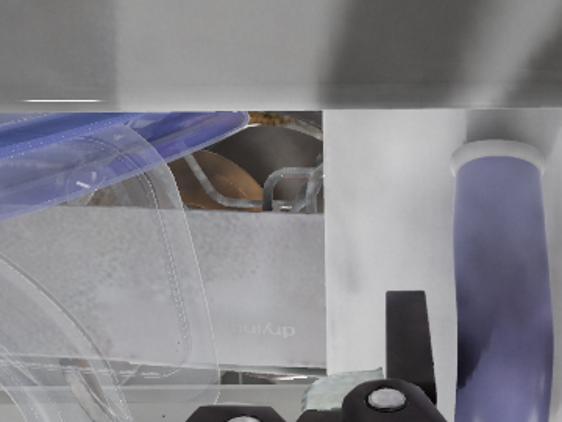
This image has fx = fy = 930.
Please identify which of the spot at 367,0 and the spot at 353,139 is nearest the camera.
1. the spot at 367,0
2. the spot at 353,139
1
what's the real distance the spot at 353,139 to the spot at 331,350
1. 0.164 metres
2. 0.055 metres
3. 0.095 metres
2
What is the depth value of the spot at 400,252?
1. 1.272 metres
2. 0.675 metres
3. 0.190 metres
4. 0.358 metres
3
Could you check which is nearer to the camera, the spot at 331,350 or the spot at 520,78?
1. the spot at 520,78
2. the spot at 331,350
1
